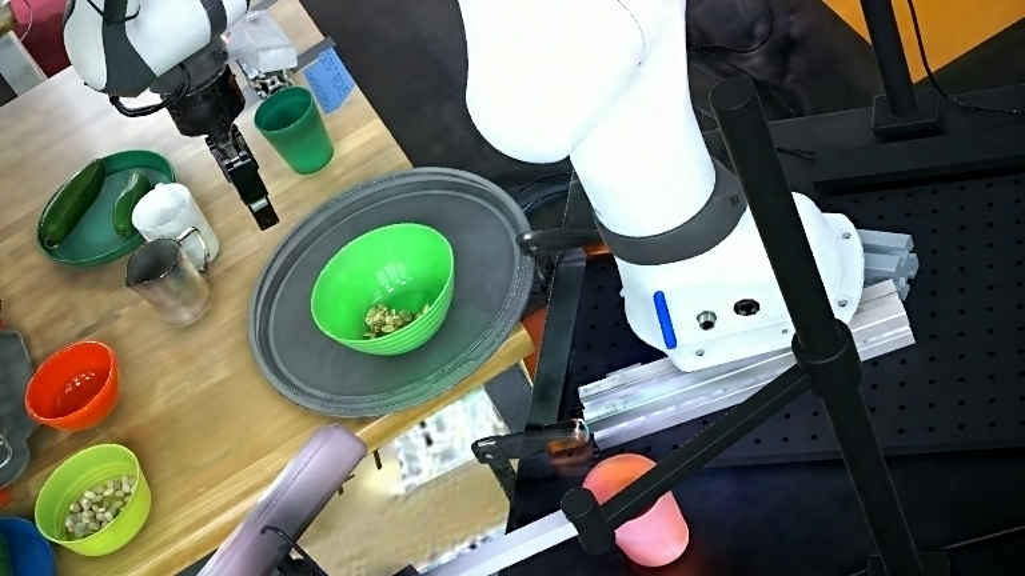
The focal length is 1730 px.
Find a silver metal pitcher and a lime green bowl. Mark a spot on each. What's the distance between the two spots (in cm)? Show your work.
Silver metal pitcher: pixel (156, 270), depth ≈ 195.1 cm
Lime green bowl: pixel (92, 459), depth ≈ 179.8 cm
Difference in the image plane ≈ 20.2 cm
Depth difference = 195.1 - 179.8 = 15.3 cm
Total distance = √(difference in the image plane² + depth difference²) = √(20.2² + 15.3²) = 25.3 cm
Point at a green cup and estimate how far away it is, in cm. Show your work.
Location: (302, 151)
Edge pixels: (271, 95), (328, 162)
Size in the image = √((328 - 271)² + (162 - 95)²) = 88 px
Physical size ≈ 10.3 cm
Distance from the camera = focal length × physical size / size in the image = 1730 × 10.3 / 88 = 202.5 cm
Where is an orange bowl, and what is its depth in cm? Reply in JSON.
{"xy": [71, 374], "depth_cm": 191.7}
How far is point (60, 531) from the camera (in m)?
1.774
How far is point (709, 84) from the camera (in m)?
3.057
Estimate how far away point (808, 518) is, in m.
1.482
